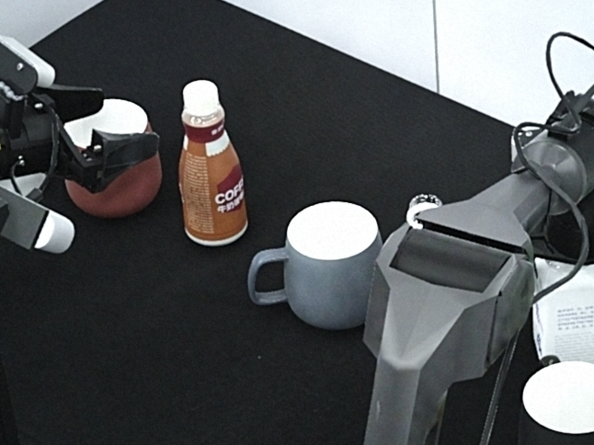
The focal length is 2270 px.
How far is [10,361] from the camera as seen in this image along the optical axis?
2.02 metres

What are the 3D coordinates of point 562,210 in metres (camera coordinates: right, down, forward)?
(0.194, -0.009, 1.659)

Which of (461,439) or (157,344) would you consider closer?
(461,439)

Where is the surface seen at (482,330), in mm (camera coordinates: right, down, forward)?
(122, 71, 1494)

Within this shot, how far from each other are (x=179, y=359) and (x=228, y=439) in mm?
114

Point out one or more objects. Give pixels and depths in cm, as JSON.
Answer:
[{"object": "orange coffee bottle", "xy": [212, 164], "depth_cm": 206.4}, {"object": "gray cup", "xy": [340, 244], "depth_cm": 206.0}]

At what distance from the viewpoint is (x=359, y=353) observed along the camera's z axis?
199.6 cm

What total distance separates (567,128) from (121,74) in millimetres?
802

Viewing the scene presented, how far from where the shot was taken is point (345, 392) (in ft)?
6.43

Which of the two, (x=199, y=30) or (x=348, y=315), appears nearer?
(x=348, y=315)

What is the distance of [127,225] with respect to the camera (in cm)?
216.2

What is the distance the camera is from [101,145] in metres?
1.92

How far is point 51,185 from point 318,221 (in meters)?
0.32

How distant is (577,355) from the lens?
1.94 m

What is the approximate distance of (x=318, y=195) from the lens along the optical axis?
217.8 centimetres

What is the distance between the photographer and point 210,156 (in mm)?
2061

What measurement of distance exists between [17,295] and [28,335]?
5.8 centimetres

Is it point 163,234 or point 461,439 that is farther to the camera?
point 163,234
